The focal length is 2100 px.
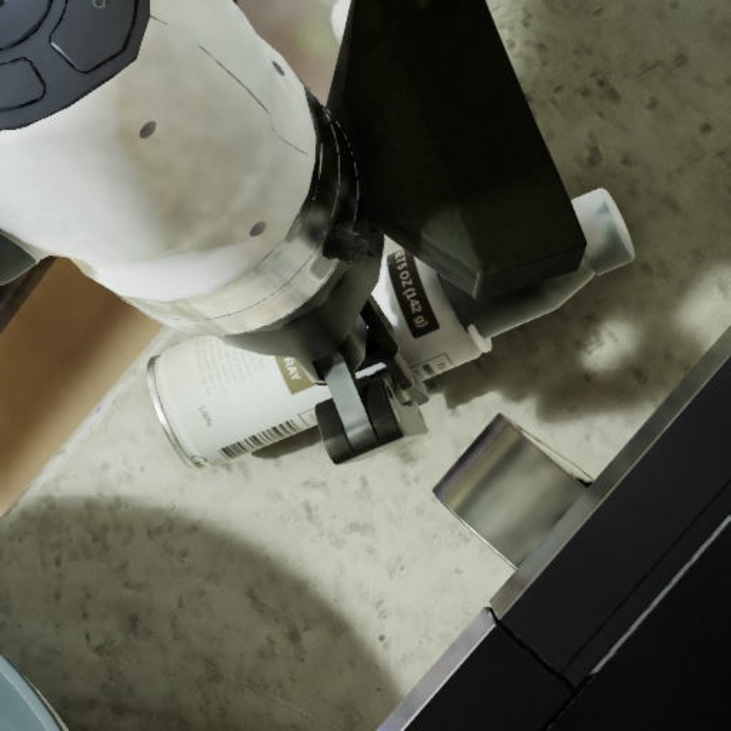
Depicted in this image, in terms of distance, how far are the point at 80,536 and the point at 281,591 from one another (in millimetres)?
92

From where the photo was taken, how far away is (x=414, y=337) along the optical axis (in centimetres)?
80.3

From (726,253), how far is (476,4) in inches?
8.35

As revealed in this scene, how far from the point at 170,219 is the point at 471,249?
0.117 metres

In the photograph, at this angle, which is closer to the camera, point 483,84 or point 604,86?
point 483,84

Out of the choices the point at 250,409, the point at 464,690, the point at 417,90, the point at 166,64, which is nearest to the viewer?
the point at 166,64

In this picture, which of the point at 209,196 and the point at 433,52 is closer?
the point at 209,196

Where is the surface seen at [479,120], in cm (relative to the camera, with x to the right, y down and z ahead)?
(3.6, -7.7, 65.7)

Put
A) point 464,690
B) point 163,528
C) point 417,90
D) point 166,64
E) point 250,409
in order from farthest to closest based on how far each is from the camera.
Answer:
point 163,528 → point 250,409 → point 417,90 → point 464,690 → point 166,64

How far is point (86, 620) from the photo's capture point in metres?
0.881

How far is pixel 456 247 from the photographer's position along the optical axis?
25.36 inches

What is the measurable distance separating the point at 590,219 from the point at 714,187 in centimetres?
7.1

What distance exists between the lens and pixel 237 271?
24.12 inches

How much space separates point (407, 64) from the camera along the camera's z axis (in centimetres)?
66.4

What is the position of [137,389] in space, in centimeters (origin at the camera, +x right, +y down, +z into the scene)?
(-9.7, 1.0, 89.0)

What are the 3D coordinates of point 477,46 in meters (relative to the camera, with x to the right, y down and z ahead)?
(0.036, -0.101, 0.667)

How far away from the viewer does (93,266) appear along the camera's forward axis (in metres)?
0.612

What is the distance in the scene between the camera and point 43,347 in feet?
5.998

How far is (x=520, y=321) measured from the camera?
81.1 centimetres

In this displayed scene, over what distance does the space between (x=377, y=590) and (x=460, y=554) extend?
0.037 m

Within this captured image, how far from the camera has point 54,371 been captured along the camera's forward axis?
1.823m

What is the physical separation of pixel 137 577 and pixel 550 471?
33.1 centimetres

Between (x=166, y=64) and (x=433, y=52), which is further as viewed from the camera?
(x=433, y=52)
